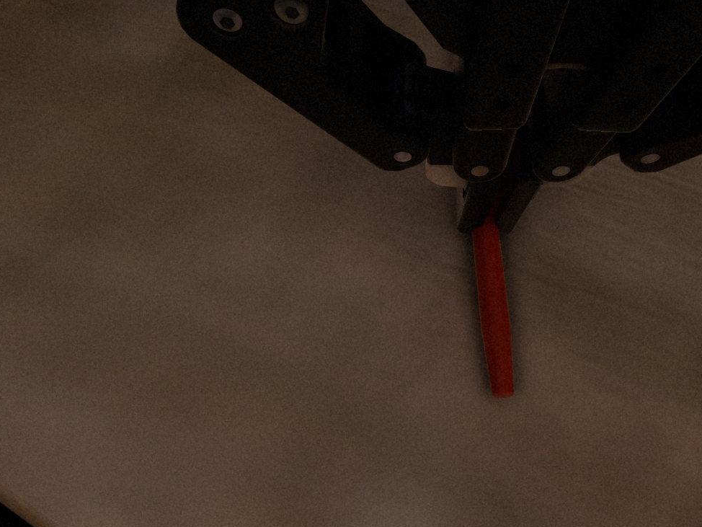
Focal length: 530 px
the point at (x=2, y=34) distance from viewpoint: 22.4 cm.
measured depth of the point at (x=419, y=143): 11.3 cm.
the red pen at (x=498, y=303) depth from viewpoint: 14.3 cm.
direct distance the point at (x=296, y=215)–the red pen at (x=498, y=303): 6.9 cm.
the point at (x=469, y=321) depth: 15.0 cm.
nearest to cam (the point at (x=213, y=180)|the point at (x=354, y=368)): The point at (x=354, y=368).
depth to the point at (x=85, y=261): 16.7 cm.
